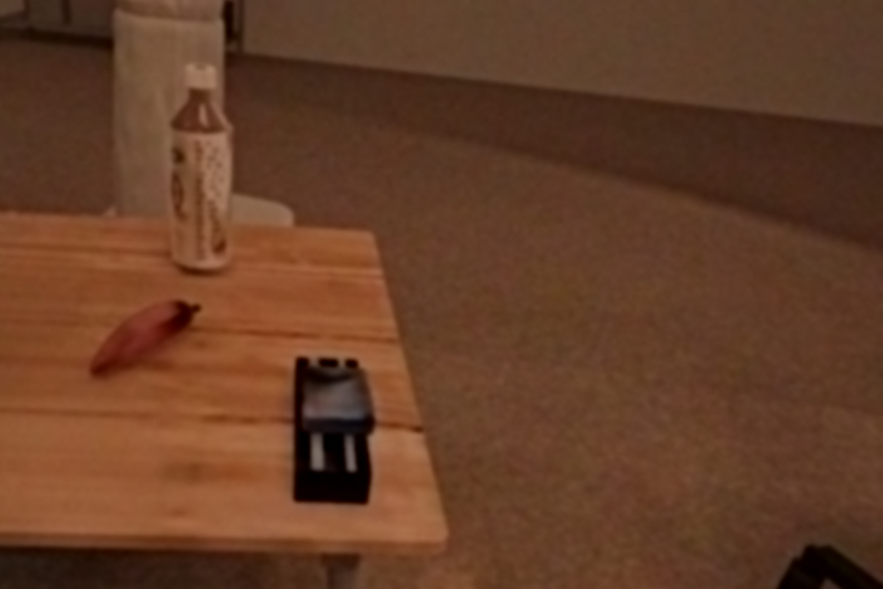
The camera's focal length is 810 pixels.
Of the black box @ [325, 465] and the bottle @ [211, 208], the one in front from the camera's view is the black box.
Physically, the bottle @ [211, 208] is about 194 millimeters in length.
Measured across, the bottle @ [211, 208] comes to 63 millimeters.
